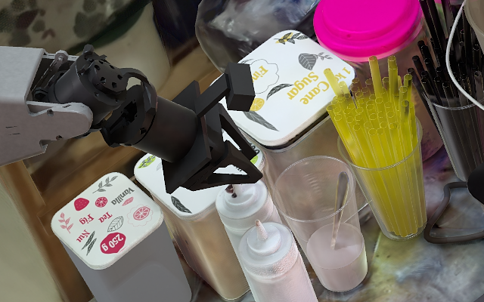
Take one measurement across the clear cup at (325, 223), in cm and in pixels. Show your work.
Physical span ~ 7.8 cm
Edges: (298, 240), (356, 205)
Span in pixels = sqrt((356 - 298)**2 + (240 - 205)**2) = 68 px
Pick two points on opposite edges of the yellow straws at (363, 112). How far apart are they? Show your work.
Physical span ~ 9.8 cm
Edges: (329, 116), (414, 108)
Span in pixels = sqrt((414 - 329)**2 + (116 - 108)**2) = 85 px
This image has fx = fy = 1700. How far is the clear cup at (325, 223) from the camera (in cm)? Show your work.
Depth = focal length * physical span / span in pixels = 1700 * 7.8 / 68 = 195.0 cm
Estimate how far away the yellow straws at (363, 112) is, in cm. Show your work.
Depth = focal length * physical span / span in pixels = 1700 * 9.8 / 85 = 196.0 cm
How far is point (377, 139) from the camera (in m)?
1.824
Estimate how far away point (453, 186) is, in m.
2.020
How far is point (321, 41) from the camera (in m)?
1.944
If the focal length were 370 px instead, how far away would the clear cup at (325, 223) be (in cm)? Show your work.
Depth = focal length * physical span / span in pixels = 370 * 7.8 / 68 = 42.4 cm
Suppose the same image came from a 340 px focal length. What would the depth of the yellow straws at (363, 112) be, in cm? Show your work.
Depth = focal length * physical span / span in pixels = 340 * 9.8 / 85 = 39.2 cm
